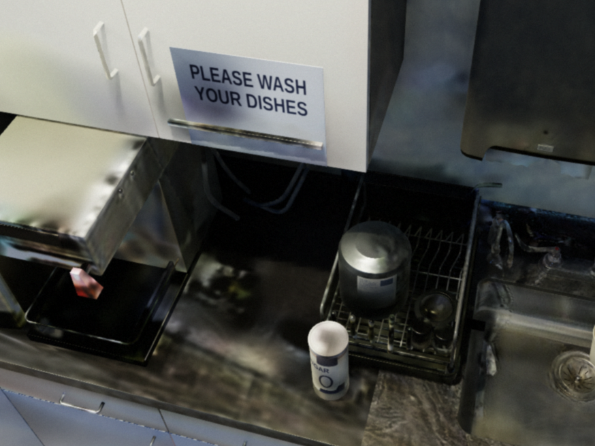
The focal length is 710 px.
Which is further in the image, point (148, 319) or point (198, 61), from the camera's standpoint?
point (148, 319)

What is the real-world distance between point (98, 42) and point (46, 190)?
0.29 meters

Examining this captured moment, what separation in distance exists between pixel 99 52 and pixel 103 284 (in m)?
0.66

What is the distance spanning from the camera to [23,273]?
62.53 inches

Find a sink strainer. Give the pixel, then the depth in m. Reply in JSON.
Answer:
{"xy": [585, 379], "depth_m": 1.634}

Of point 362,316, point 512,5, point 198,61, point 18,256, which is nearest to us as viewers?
point 512,5

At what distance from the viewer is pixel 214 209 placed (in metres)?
1.76

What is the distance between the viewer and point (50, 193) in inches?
49.66

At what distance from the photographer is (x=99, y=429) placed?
5.691 ft

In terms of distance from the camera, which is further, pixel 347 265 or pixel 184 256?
pixel 184 256

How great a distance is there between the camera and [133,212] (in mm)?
1348

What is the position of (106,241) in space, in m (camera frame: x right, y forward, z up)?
(-0.338, 1.269, -0.032)

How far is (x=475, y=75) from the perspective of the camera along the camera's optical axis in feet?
3.80

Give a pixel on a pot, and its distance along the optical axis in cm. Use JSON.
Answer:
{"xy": [384, 261], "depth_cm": 139.4}

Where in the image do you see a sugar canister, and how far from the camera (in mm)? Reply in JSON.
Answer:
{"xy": [334, 372], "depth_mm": 1369}

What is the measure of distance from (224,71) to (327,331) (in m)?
0.53

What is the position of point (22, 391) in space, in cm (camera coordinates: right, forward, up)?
(-64.1, 169.1, -39.3)

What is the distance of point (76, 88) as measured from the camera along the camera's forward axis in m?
1.29

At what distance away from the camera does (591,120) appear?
3.751ft

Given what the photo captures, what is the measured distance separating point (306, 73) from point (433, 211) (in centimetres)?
68.2
